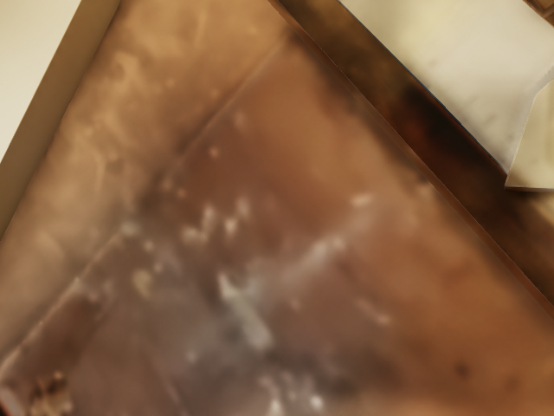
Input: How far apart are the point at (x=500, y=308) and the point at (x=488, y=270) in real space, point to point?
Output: ~0.4 inches
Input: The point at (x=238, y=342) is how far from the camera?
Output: ~8.5 inches
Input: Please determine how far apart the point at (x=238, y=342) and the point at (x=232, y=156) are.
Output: ~2.3 inches
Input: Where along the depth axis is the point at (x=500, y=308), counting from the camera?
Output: ~7.7 inches
